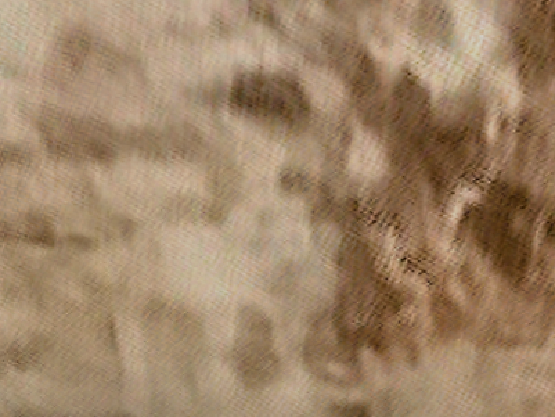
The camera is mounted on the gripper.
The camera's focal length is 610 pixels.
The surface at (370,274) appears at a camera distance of 5.9 inches.
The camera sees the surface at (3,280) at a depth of 5.6 inches.
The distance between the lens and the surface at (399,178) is 5.8 inches.
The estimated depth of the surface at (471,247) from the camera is 6.0 inches.
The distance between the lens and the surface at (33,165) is 5.4 inches.
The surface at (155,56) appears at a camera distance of 5.4 inches.
